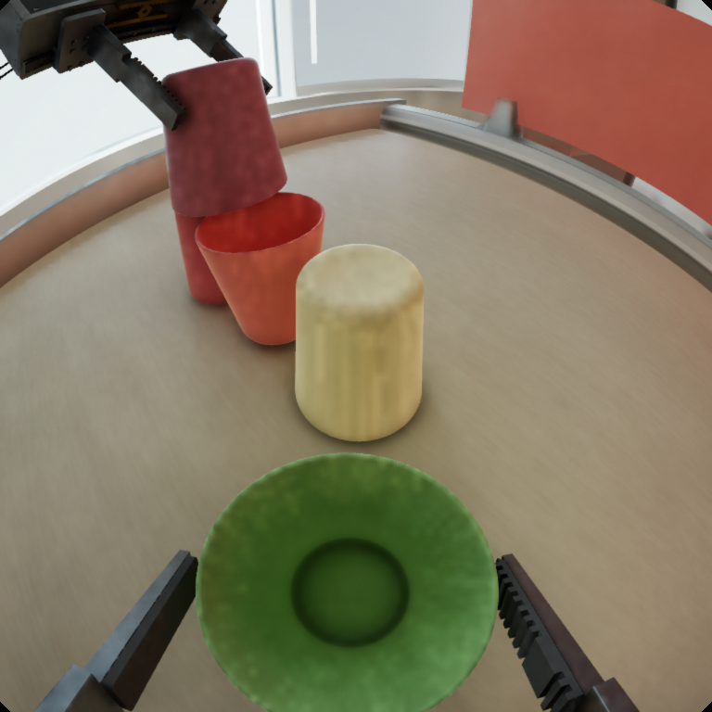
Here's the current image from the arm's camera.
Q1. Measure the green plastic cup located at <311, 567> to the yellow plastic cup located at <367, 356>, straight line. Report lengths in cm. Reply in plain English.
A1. The distance from the green plastic cup located at <311, 567> to the yellow plastic cup located at <367, 356> is 10.1 centimetres.

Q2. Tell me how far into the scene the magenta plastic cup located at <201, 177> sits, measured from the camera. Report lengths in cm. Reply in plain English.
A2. The z-distance from the camera to the magenta plastic cup located at <201, 177> is 15.1 centimetres.

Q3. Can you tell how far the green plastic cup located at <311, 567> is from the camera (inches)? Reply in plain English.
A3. Along the camera's viewing axis, the green plastic cup located at <311, 567> is 5.4 inches out.

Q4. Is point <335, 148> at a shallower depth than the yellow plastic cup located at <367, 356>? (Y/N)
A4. N

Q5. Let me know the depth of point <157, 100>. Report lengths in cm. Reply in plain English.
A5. The camera sees point <157, 100> at a depth of 11.4 centimetres.

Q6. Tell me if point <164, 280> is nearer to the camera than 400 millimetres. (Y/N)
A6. Y

